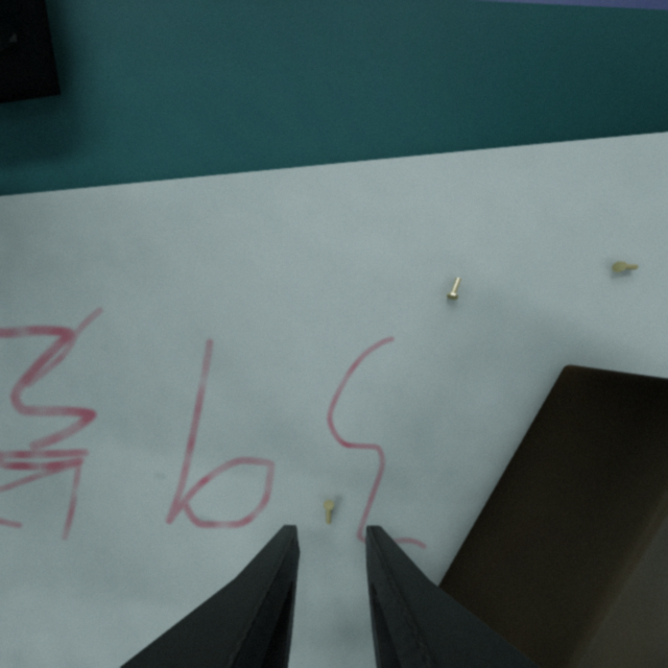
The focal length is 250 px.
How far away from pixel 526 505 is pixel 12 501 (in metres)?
0.208

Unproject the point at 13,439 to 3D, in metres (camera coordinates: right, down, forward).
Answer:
(-0.136, 0.045, 0.106)

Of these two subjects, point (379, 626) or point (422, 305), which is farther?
point (422, 305)

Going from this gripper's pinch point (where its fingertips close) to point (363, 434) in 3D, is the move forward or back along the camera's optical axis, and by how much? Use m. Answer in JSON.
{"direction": "forward", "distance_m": 0.023}

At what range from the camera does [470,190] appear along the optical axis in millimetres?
107

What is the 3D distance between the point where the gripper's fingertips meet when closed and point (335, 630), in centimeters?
6.2

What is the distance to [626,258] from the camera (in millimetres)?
108

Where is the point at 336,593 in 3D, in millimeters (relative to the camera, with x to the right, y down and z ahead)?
(1, 113, 109)

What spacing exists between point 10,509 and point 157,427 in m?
0.071

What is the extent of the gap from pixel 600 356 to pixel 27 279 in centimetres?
24.7

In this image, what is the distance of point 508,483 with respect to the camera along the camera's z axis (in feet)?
0.335

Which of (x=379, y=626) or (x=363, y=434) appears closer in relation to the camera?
(x=379, y=626)

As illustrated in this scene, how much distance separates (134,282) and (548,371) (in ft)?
0.596

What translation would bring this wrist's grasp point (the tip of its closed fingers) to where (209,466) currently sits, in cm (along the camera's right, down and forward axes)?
(-5.3, -1.5, 2.2)

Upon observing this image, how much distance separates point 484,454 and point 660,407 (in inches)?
2.19

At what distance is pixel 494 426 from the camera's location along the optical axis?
0.356 ft

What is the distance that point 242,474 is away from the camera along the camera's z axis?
10.7 centimetres

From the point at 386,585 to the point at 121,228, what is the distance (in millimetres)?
151

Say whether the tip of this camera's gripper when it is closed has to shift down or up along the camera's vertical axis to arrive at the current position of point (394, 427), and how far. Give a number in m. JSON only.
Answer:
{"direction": "up", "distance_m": 0.031}

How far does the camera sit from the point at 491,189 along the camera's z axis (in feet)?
0.352

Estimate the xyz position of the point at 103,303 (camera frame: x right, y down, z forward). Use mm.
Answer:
(-97, -13, 106)

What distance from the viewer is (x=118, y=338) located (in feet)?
0.348

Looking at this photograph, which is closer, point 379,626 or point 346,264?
point 379,626

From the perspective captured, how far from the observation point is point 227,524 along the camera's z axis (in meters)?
0.108

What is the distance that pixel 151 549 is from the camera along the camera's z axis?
0.352ft
